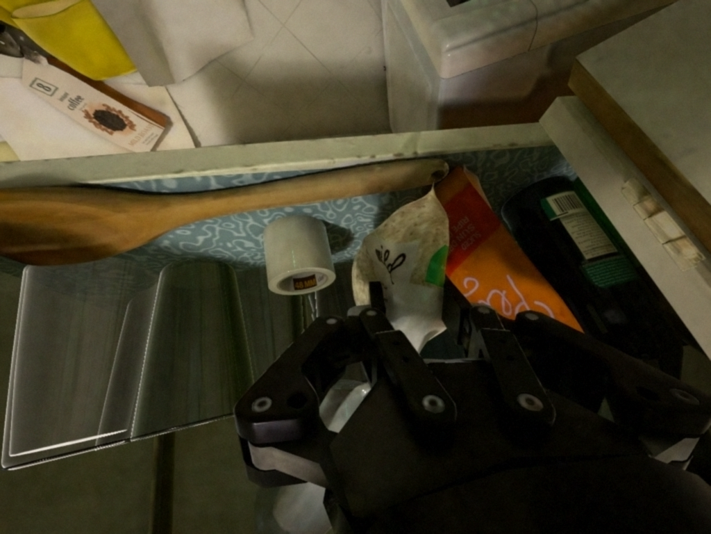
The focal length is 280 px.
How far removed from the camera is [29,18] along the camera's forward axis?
30.6 centimetres

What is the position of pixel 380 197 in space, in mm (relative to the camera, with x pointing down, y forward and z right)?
(-59, 233, 21)

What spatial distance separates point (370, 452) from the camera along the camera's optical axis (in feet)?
0.221

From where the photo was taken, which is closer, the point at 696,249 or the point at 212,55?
the point at 696,249

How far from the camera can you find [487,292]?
21.0 cm

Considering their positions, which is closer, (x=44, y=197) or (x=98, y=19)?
(x=44, y=197)

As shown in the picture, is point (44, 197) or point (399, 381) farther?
point (44, 197)

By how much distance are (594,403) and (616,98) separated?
174 millimetres

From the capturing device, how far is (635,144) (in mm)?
161

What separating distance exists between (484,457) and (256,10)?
0.541m

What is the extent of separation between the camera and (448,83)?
0.259 metres

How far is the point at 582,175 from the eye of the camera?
7.75 inches

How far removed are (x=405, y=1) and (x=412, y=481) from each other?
40.4 centimetres

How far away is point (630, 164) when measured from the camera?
181 mm

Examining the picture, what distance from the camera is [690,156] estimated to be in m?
0.140

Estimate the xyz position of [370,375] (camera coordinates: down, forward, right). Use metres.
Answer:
(0.047, 0.120, 0.007)

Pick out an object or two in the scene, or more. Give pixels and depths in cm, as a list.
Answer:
- wooden utensil (98, 217): 17.1 cm
- transparent drinking glasses (191, 330): 21.4 cm

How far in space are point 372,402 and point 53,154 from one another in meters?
0.704
